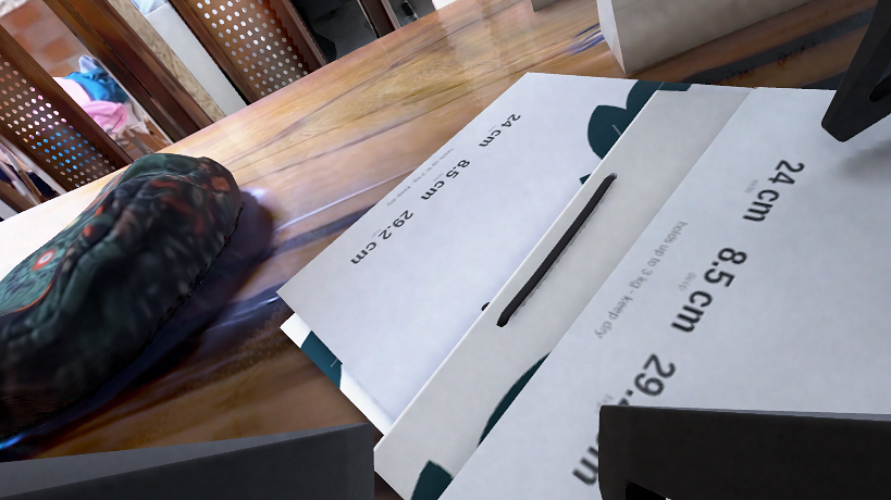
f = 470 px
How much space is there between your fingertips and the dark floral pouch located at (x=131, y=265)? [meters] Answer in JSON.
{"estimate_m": 0.313}
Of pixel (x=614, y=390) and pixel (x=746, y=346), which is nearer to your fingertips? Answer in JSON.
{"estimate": "pixel (x=614, y=390)"}
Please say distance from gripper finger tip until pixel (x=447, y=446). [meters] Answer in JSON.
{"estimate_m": 0.092}
